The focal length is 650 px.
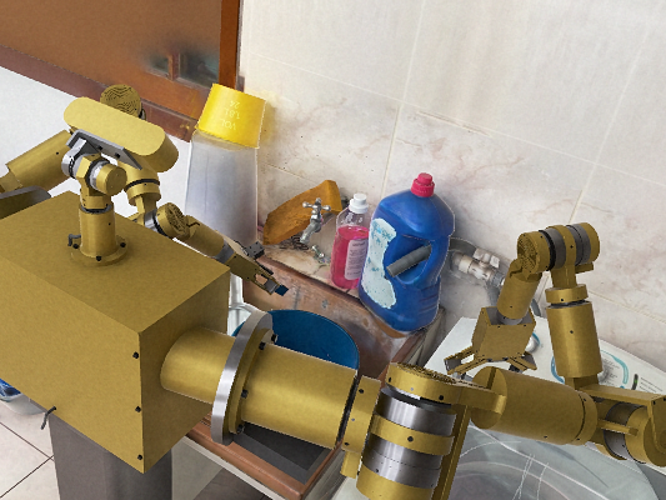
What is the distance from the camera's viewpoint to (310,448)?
2.698 ft

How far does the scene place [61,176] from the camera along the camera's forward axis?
1214 mm

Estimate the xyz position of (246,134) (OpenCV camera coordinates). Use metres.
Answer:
(-0.201, -0.270, 1.516)

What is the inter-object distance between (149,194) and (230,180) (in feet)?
1.275

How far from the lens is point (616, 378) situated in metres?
1.338

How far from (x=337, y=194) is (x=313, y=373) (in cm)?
80.4

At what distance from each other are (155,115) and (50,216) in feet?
3.143

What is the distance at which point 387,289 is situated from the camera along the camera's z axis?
145.3cm

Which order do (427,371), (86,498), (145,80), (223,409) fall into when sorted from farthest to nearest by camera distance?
1. (145,80)
2. (86,498)
3. (427,371)
4. (223,409)

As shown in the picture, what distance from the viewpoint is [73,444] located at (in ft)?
3.209

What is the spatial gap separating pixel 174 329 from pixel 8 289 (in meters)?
0.240

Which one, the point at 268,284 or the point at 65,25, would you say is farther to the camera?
the point at 65,25

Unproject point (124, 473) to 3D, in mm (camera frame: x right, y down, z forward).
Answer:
(-318, 340, 987)

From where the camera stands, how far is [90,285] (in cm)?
79.4

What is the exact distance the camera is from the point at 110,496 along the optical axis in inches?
39.15

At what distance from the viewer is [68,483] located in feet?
3.437

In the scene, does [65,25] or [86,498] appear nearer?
[86,498]
